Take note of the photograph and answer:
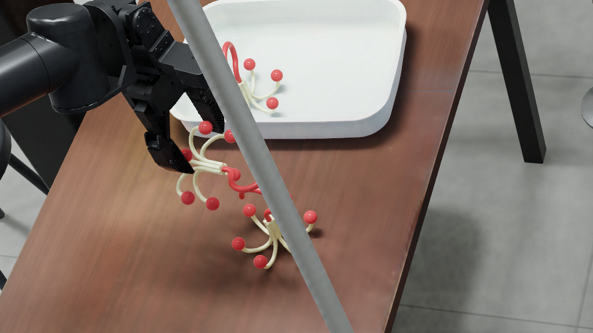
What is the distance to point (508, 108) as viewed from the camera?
3.098 meters

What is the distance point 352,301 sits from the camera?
2023 mm

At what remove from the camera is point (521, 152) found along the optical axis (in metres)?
3.019

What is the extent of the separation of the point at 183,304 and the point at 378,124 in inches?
15.45

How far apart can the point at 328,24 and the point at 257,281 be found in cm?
47.7

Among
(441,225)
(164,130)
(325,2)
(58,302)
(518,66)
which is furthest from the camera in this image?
(441,225)

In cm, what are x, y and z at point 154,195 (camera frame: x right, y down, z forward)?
(-21.8, 4.4, 223.4)

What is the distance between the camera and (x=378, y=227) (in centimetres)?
208.6

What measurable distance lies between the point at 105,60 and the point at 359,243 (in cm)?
48.1

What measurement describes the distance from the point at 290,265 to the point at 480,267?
2.878 ft

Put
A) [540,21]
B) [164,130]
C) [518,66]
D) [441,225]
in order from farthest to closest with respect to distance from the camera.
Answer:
1. [540,21]
2. [441,225]
3. [518,66]
4. [164,130]

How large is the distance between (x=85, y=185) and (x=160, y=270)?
22.8cm

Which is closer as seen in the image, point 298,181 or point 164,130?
point 164,130

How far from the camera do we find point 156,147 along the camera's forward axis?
1912 millimetres

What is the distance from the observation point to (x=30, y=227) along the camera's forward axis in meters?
3.257

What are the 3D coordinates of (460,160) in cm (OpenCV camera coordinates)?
(34.2, -1.3, 305.0)

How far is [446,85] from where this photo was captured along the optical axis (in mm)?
2209

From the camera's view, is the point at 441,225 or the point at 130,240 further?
the point at 441,225

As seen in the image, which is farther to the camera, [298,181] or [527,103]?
[527,103]

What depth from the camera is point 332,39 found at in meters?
2.325

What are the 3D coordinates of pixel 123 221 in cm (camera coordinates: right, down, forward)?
(-26.3, 8.4, 221.9)

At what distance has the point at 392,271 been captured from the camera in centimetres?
203.4

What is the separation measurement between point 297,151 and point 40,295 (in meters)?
0.441
